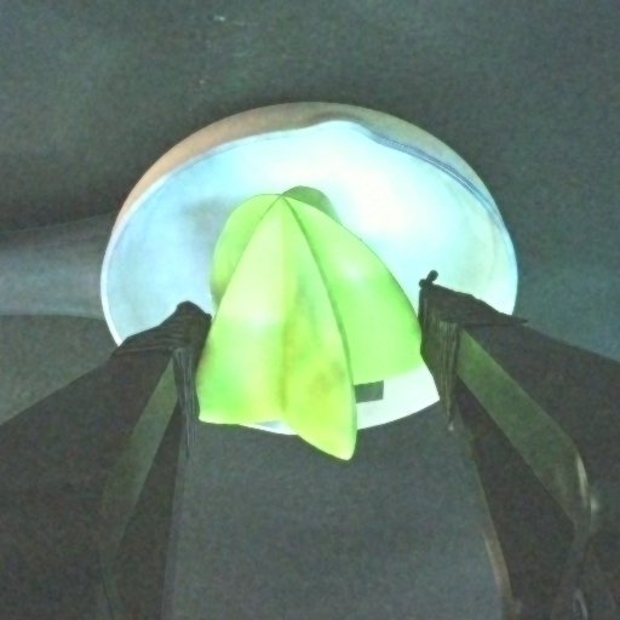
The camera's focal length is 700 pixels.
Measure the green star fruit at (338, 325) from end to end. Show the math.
Actual size ~ 4.6 cm
Edge pixels: (210, 291), (420, 348)
Size in the image = sqrt((420 - 210)**2 + (348 - 291)**2) = 218 px
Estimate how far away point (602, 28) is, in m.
0.181
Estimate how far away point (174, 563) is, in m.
0.118
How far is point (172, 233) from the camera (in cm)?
21.2
